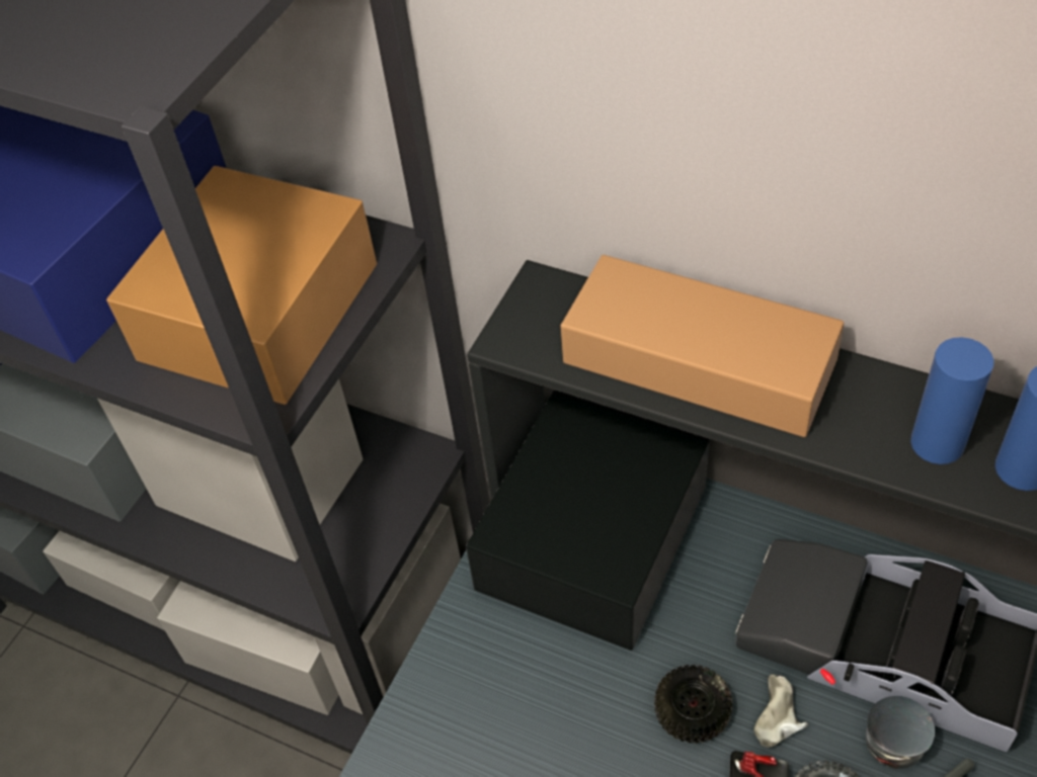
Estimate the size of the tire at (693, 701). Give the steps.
Real size: about 9.8 cm
Edges: (693, 664), (693, 742)
Apparent size = 742 - 664 = 78 px
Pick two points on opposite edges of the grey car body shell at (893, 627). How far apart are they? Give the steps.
Real size: about 36.1 cm
Edges: (758, 577), (1030, 678)
Apparent size = sqrt((1030 - 758)^2 + (678 - 577)^2) = 290 px
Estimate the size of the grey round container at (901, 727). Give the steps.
Real size: about 8.8 cm
Edges: (900, 696), (900, 768)
Apparent size = 768 - 696 = 72 px
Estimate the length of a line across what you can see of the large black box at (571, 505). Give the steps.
Real size: about 25.8 cm
Edges: (505, 476), (676, 552)
Apparent size = sqrt((676 - 505)^2 + (552 - 476)^2) = 187 px
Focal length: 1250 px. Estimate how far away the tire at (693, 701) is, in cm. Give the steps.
Depth = focal length * real size / apparent size = 1250 * 9.8 / 78 = 157.1 cm
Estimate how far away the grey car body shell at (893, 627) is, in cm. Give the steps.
Depth = focal length * real size / apparent size = 1250 * 36.1 / 290 = 155.6 cm
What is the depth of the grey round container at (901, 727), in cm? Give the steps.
Depth = focal length * real size / apparent size = 1250 * 8.8 / 72 = 152.8 cm
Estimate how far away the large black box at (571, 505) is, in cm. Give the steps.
Depth = focal length * real size / apparent size = 1250 * 25.8 / 187 = 172.5 cm
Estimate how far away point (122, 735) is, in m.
2.455
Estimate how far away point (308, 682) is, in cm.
222.6
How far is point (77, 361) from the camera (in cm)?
160.0
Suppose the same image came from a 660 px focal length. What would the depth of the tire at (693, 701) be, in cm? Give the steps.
Depth = focal length * real size / apparent size = 660 * 9.8 / 78 = 82.9 cm
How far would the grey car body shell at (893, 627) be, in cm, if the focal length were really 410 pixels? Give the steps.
Depth = focal length * real size / apparent size = 410 * 36.1 / 290 = 51.0 cm
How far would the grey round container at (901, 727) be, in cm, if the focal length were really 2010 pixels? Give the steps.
Depth = focal length * real size / apparent size = 2010 * 8.8 / 72 = 245.7 cm
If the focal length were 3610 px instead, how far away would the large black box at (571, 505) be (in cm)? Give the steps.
Depth = focal length * real size / apparent size = 3610 * 25.8 / 187 = 498.1 cm
